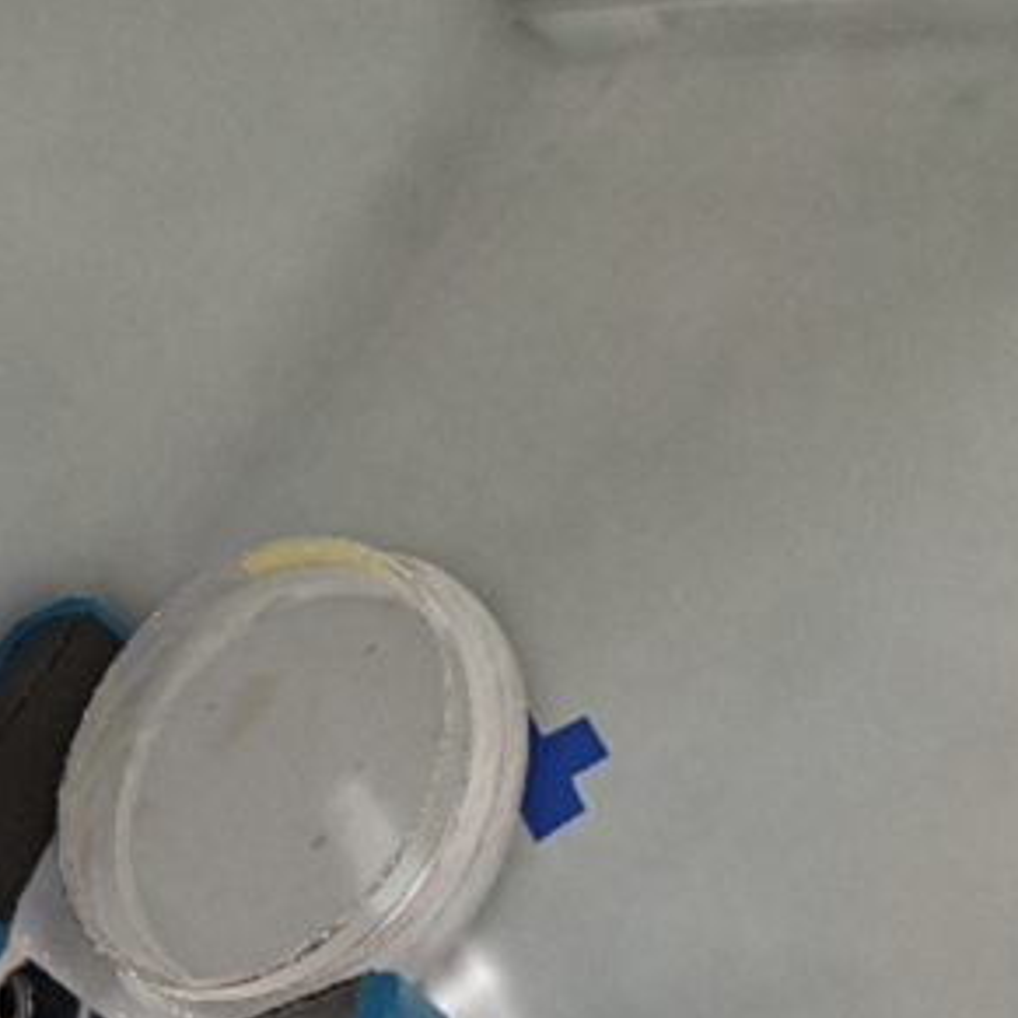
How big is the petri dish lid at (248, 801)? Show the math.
Physical span ≈ 9.0 cm
Opposite edges: (154, 989), (374, 550)
Span in the image = √((374 - 154)² + (989 - 550)²) = 491 px
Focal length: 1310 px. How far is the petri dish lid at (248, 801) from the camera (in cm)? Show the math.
Depth = focal length · physical span / span in the image = 1310 · 9.0 / 491 = 24.0 cm
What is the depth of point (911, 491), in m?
0.222
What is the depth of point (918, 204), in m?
0.256
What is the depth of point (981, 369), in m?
0.228
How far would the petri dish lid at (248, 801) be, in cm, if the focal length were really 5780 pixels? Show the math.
Depth = focal length · physical span / span in the image = 5780 · 9.0 / 491 = 105.9 cm
